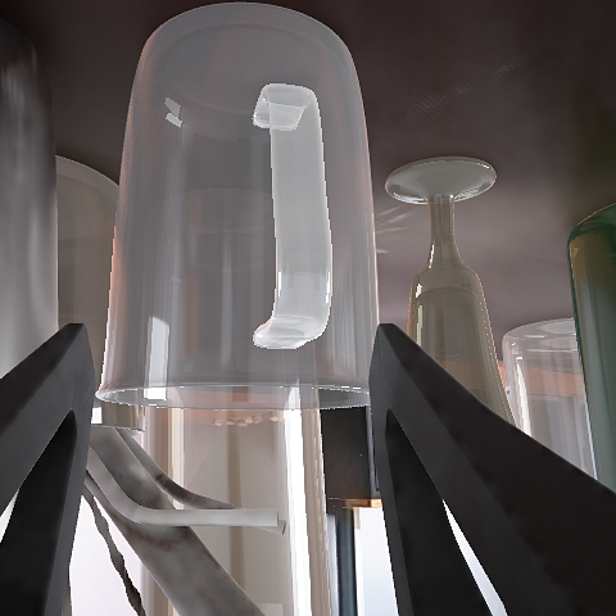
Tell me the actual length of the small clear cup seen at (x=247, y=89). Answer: 0.109 metres.
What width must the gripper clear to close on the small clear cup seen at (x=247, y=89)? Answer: 0.060 metres.
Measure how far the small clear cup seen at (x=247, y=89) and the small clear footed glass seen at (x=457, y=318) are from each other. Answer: 0.123 metres.
